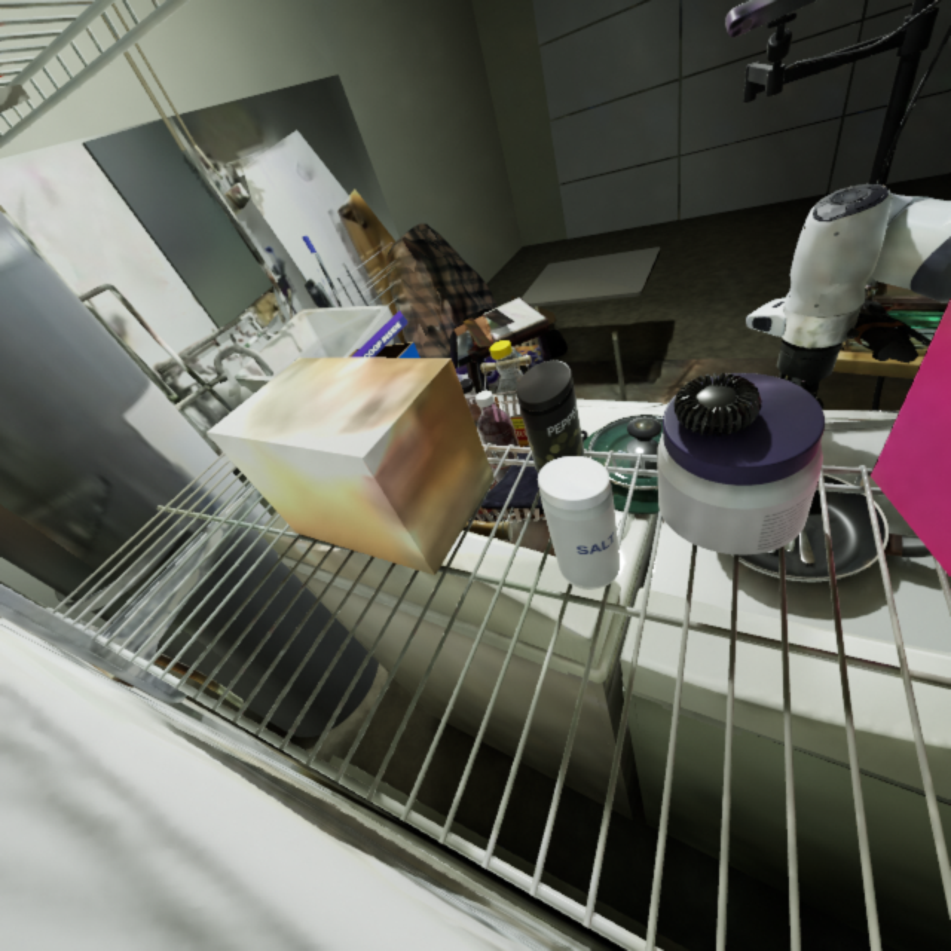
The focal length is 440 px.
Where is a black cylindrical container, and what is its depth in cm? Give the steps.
Position in the image: (556, 439)
Edges: (523, 421), (577, 410)
Size in the image = √((577 - 523)² + (421 - 410)²) = 55 px
Physical size ≈ 4.5 cm
Depth = focal length × physical size / size in the image = 440 × 4.5 / 55 = 36.0 cm
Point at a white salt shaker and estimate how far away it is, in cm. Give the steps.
Position in the image: (574, 483)
Edges: (550, 530), (614, 514)
Size in the image = √((614 - 550)² + (530 - 514)²) = 66 px
Physical size ≈ 4.0 cm
Depth = focal length × physical size / size in the image = 440 × 4.0 / 66 = 26.7 cm
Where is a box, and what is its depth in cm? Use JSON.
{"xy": [332, 433], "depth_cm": 29.6}
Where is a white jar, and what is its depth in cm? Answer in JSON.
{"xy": [763, 520], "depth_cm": 26.3}
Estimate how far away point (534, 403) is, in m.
0.339
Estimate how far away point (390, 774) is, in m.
1.392
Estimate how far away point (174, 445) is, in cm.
100.2
